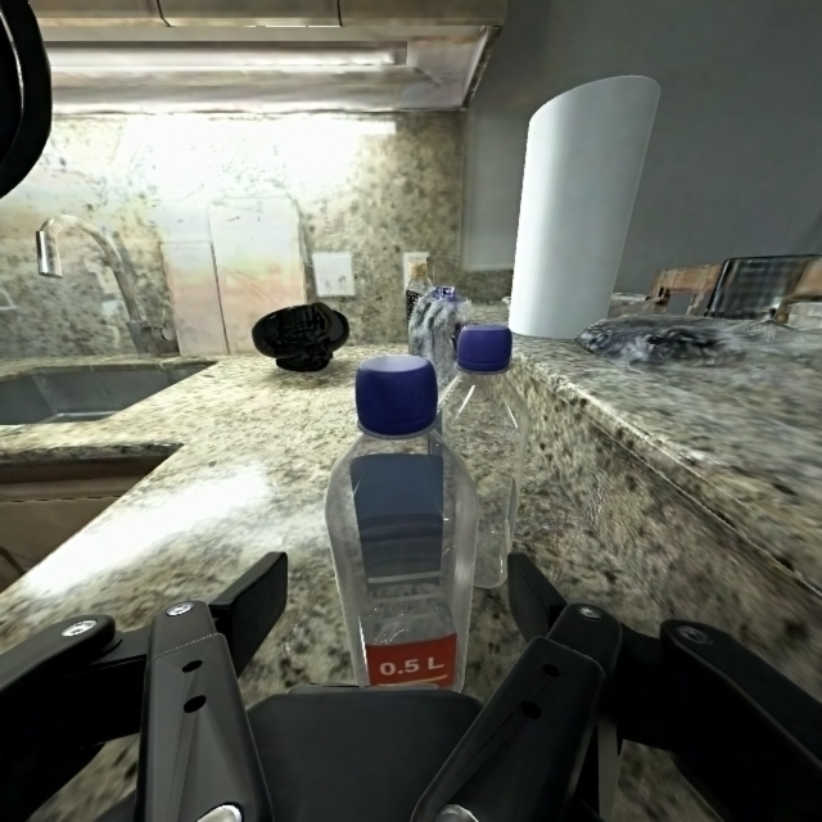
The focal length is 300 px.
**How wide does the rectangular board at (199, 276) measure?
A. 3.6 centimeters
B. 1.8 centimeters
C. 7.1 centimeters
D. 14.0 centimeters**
D

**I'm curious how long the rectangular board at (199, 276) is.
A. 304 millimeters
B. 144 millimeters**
A

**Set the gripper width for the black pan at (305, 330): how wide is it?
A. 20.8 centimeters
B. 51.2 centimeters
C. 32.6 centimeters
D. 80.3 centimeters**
A

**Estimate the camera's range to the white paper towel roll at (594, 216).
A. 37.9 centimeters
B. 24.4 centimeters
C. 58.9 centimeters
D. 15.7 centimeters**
A

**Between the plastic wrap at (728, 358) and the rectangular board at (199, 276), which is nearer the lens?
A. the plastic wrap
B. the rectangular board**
A

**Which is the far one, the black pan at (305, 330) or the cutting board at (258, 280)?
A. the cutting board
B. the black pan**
A

